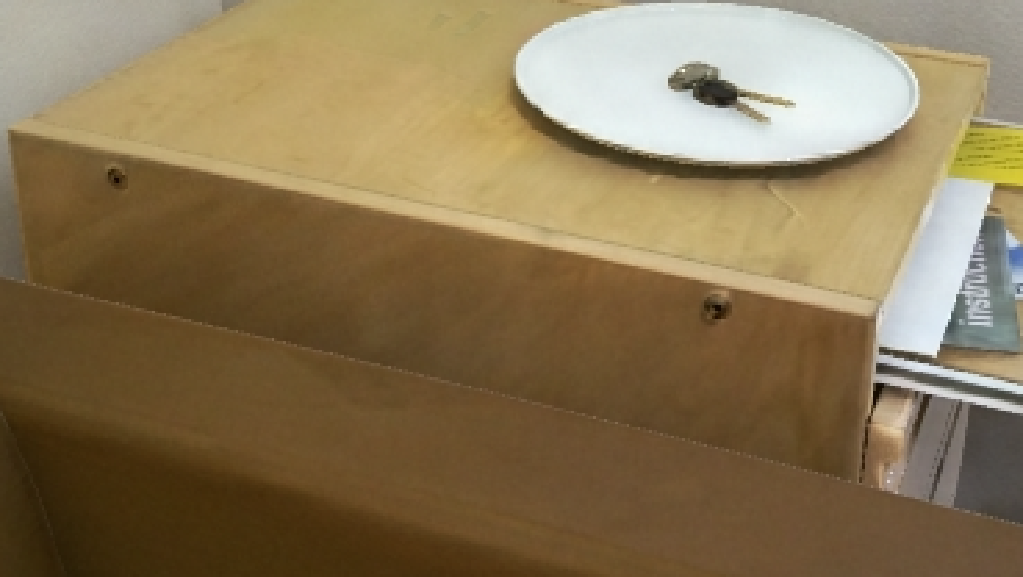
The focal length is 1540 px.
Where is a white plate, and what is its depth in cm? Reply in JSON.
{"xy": [838, 92], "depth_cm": 101.7}
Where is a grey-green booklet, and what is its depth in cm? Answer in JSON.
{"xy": [988, 309], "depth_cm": 84.0}
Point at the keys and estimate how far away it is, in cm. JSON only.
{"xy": [705, 92], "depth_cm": 99.6}
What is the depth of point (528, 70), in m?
1.025
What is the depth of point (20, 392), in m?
0.776
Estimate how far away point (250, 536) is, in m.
0.736
